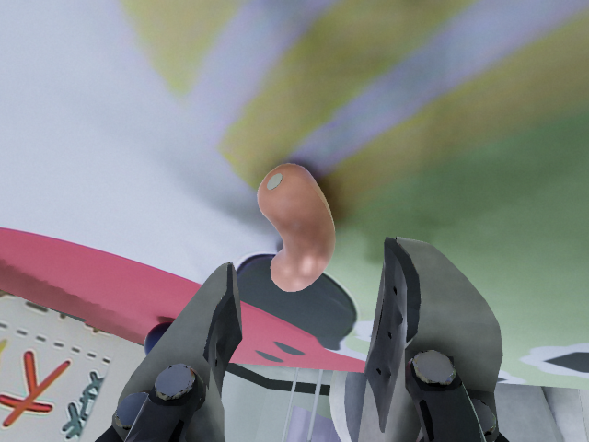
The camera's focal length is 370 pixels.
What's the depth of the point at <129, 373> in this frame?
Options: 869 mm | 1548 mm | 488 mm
488 mm
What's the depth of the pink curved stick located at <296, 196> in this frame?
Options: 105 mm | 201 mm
105 mm
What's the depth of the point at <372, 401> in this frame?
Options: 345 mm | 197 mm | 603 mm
345 mm
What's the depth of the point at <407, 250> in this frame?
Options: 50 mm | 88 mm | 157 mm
88 mm
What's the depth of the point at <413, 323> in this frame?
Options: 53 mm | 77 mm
77 mm
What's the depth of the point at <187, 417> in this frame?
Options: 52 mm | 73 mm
73 mm
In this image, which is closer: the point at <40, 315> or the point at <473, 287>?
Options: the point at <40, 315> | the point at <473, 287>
the point at <473, 287>
